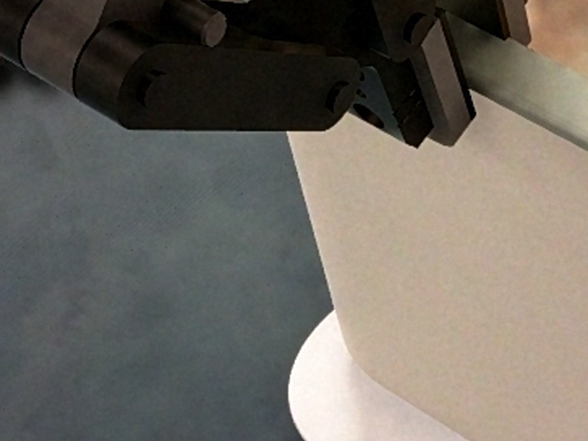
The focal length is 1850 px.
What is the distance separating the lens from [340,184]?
38.2 centimetres

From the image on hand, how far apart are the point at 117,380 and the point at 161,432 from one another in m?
0.021

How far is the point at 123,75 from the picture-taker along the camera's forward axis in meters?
0.227

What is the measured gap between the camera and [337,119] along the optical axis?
277mm

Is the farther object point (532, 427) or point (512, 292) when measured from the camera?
point (532, 427)

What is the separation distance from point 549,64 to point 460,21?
18 millimetres

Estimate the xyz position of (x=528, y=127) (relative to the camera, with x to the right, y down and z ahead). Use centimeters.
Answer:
(4.0, -1.6, 31.3)

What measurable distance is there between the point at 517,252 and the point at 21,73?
25.5 cm

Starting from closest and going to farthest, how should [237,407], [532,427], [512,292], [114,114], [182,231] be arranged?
[114,114], [512,292], [532,427], [237,407], [182,231]

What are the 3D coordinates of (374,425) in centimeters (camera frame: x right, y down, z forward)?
(2.0, 5.2, 46.6)

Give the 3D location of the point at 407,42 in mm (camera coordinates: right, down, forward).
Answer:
(17, -27, 284)

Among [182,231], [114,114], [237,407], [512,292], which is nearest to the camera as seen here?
[114,114]

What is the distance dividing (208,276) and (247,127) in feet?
0.849

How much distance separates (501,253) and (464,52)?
0.056m

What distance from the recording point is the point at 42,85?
1.851ft

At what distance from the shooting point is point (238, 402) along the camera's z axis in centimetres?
48.5

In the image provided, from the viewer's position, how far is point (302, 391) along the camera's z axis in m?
0.481

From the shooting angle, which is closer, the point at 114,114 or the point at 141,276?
the point at 114,114

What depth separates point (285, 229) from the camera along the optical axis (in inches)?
20.57

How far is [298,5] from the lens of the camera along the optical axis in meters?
0.277

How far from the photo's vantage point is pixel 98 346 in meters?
0.500

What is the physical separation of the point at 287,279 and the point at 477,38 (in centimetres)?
20.3

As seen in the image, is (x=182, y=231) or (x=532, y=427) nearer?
(x=532, y=427)
